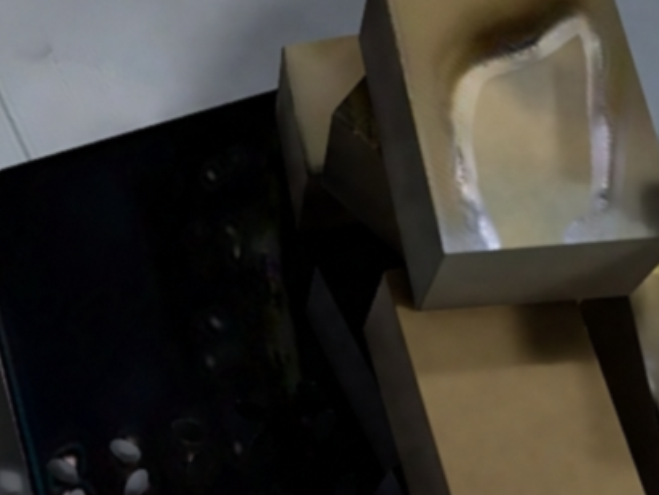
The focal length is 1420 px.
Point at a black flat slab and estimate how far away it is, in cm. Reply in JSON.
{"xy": [139, 288], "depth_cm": 92.9}
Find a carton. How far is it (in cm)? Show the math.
Position in the image: (486, 159)
Endpoints: (382, 149), (644, 93)
Size in pixels = sqrt((644 - 382)^2 + (149 - 93)^2) = 268 px
Real size: about 12.9 cm
Distance = focal length * real size / size in pixels = 1420 * 12.9 / 268 = 68.4 cm
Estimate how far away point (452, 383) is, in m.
0.681
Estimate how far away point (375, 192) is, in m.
0.778
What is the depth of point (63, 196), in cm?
95.8
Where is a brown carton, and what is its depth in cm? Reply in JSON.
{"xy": [519, 384], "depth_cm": 67.9}
